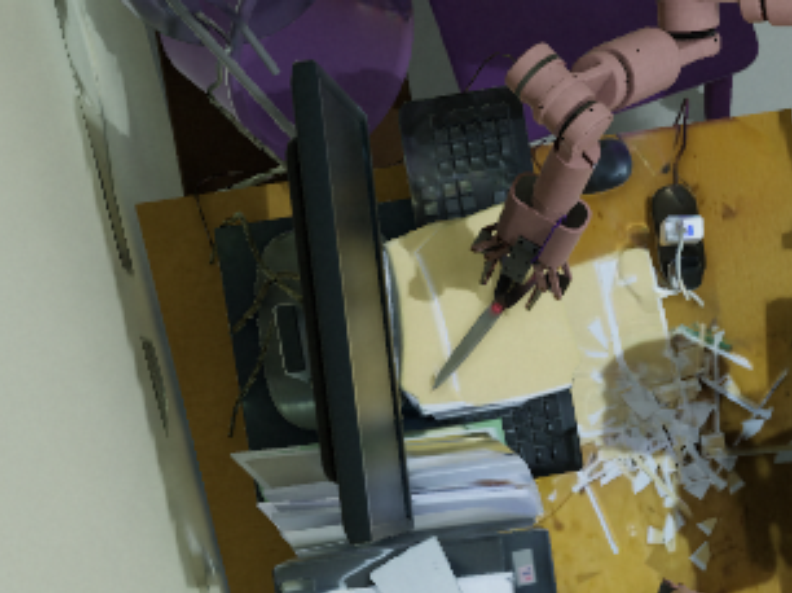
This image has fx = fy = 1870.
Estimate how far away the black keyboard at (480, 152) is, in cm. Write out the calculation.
True size ~ 14.8 cm
Opposite edges: (406, 165), (530, 144)
Size in pixels = sqrt((530 - 406)**2 + (165 - 144)**2) = 126 px
Depth = focal length * true size / size in pixels = 1870 * 14.8 / 126 = 219.7 cm
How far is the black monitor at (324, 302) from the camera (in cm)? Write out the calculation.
True size ~ 46.7 cm
Opposite edges: (296, 62), (353, 543)
Size in pixels = sqrt((353 - 296)**2 + (543 - 62)**2) = 484 px
Depth = focal length * true size / size in pixels = 1870 * 46.7 / 484 = 180.4 cm
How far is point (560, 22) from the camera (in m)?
2.608
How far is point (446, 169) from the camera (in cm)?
219.9
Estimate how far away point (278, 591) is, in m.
2.171
